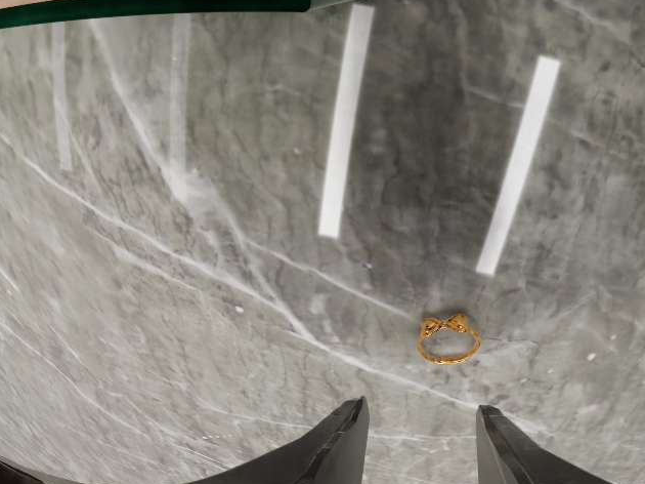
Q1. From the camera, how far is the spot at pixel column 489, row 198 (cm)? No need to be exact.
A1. 12

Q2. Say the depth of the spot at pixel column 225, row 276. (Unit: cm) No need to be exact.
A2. 15

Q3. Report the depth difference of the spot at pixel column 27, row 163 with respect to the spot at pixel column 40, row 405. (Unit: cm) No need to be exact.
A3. -11

